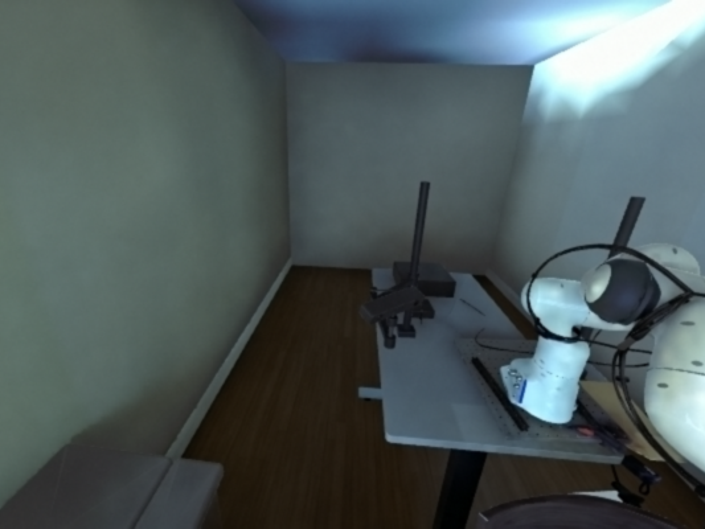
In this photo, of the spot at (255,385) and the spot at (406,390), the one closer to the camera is the spot at (406,390).
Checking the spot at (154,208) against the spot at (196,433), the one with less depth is the spot at (154,208).
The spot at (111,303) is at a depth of one hundred seven centimetres.
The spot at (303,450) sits one hundred sixty-seven centimetres from the camera.
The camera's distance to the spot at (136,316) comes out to one hundred twenty-one centimetres.
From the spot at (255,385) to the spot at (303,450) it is sixty-one centimetres.
